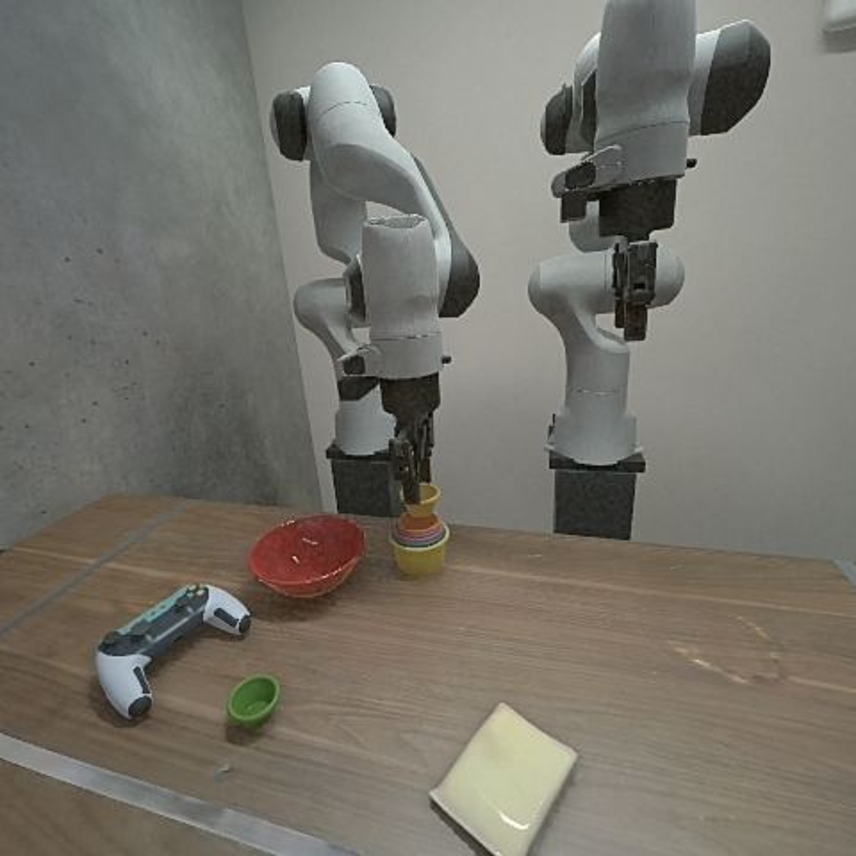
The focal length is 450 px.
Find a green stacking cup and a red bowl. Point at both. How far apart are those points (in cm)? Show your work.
Green stacking cup: pixel (257, 703), depth ≈ 45.8 cm
Red bowl: pixel (291, 551), depth ≈ 68.1 cm
Offset in the image plane ≈ 9.4 cm
Depth offset = 68.1 - 45.8 = 22.3 cm
Straight-line distance = sqrt(offset in the image plane^2 + depth offset^2) = sqrt(9.4^2 + 22.3^2) = 24.2 cm
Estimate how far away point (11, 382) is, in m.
0.816
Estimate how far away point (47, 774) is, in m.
0.411
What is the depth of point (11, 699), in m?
0.494
